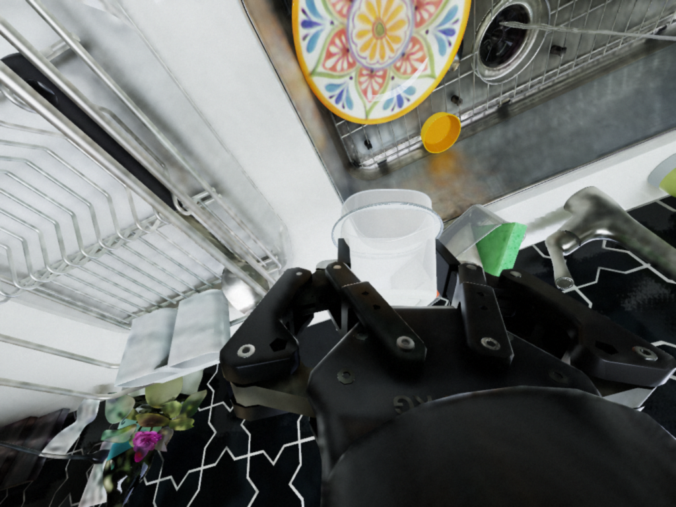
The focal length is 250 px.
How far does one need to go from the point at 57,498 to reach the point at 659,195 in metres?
1.385

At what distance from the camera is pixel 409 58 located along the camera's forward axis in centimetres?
41.2

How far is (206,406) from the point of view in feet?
1.838

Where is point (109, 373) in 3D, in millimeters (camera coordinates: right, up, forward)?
(-538, -284, 591)

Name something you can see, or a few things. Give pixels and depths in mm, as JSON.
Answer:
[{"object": "metal dish rack", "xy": [42, 104], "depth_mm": 119}, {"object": "potted plant", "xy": [180, 401], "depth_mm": 451}, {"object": "grey utensil holder", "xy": [160, 352], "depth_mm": 334}, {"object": "sink grid", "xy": [459, 102], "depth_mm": 484}]

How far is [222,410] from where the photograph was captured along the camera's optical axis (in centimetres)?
54.0

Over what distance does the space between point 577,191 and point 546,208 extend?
0.150 ft

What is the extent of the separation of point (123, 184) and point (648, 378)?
1.199 feet

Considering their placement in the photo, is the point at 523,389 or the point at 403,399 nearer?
the point at 523,389

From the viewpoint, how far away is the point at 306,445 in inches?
17.24

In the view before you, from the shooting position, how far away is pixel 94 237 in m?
0.310

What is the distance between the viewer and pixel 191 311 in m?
0.347

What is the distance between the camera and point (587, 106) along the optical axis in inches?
17.78

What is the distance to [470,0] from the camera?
1.198 feet

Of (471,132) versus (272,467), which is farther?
(471,132)

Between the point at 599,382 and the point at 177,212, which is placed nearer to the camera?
the point at 599,382

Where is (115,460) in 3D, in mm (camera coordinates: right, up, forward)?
(-399, -371, 449)

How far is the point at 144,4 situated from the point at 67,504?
938 millimetres
